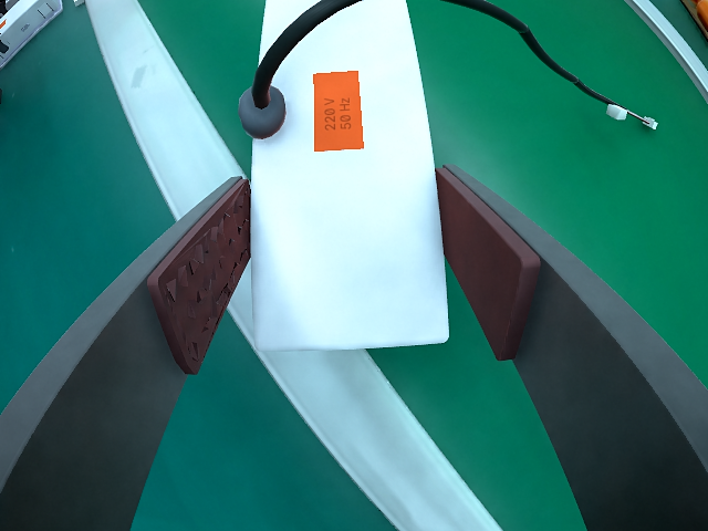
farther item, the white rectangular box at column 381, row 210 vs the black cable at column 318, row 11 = white rectangular box
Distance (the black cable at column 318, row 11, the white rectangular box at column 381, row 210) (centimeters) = 5.1
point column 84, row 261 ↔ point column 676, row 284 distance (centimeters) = 36.1
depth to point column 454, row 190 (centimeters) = 7.3
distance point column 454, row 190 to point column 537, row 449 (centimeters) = 15.1
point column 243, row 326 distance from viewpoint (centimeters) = 14.5
